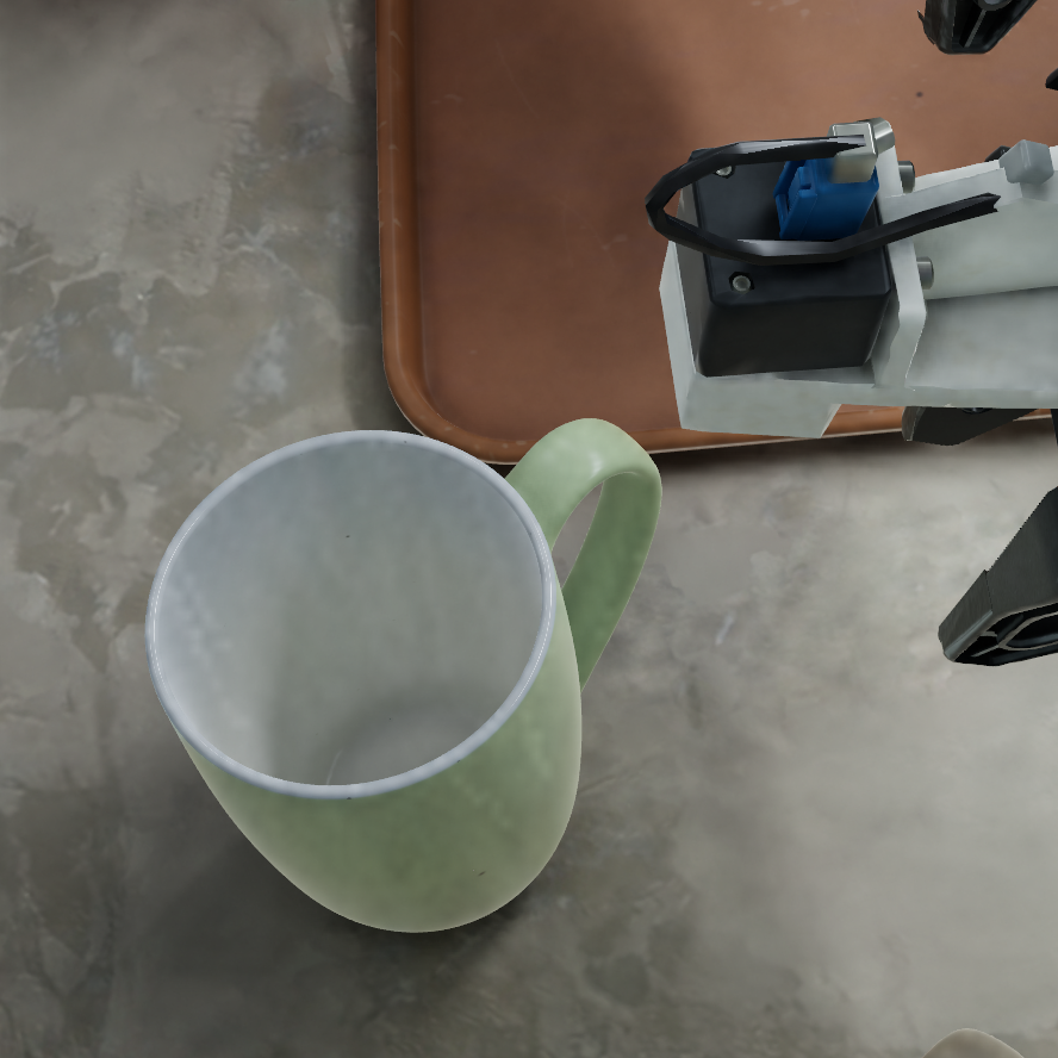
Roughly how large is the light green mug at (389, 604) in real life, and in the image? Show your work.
Actual size ~ 10.0 cm
Edge pixels: (304, 892), (438, 441)
Size in the image = sqrt((438 - 304)**2 + (892 - 441)**2) = 470 px
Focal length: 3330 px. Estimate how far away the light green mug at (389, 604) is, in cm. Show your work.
Distance = focal length * actual size / size in the image = 3330 * 10.0 / 470 = 70.9 cm
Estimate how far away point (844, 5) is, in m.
0.864
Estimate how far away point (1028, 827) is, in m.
0.752
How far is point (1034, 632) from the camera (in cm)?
63.6
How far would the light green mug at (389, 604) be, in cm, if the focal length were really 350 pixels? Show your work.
Distance = focal length * actual size / size in the image = 350 * 10.0 / 470 = 7.4 cm
